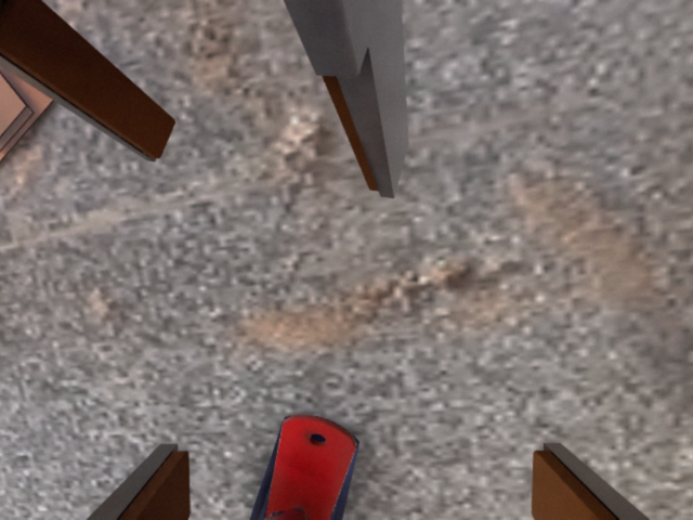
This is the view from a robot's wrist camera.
Which is nearest the camera out of the red plane iron at pixel (308, 467) and pixel (72, 86)? -> Pixel (72, 86).
From this vantage point, how far off is pixel (538, 456)? -> 7.2cm.
Pixel (572, 455) or pixel (285, 514), which one's closer? -> Pixel (572, 455).
